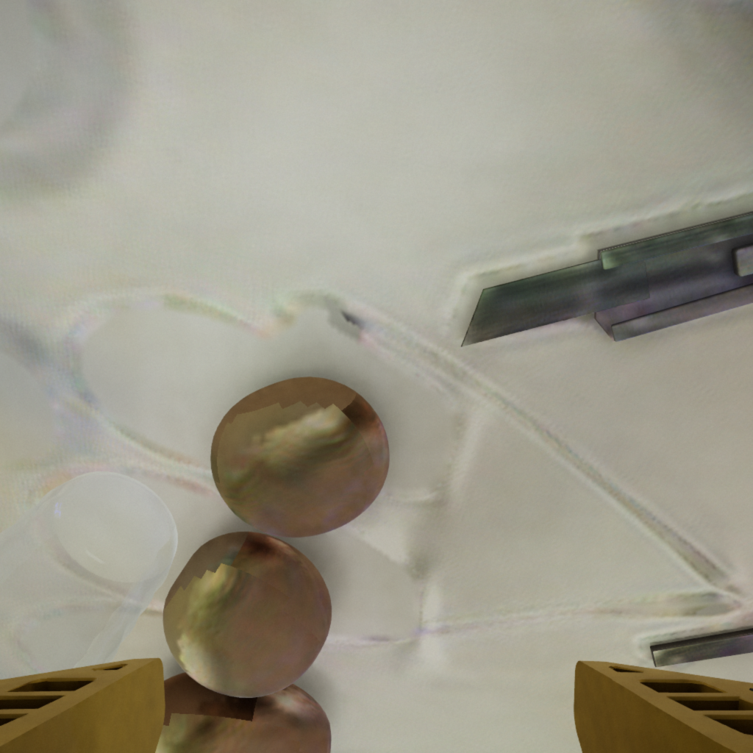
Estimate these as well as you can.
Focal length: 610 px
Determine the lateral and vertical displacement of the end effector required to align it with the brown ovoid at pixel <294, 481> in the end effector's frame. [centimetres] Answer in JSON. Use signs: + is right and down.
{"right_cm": -2.3, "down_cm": -2.9}
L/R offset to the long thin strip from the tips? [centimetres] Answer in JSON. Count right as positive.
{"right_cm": 12.4}
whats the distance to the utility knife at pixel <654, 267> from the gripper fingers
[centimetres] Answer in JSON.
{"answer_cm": 14.9}
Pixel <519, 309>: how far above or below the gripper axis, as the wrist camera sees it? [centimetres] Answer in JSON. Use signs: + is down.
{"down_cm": -8.2}
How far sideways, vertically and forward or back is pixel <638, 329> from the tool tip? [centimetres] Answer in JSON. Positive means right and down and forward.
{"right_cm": 8.6, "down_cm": -7.5, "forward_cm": 7.7}
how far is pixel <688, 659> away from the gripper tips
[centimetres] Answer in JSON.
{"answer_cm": 17.3}
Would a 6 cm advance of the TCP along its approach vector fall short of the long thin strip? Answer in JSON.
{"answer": true}
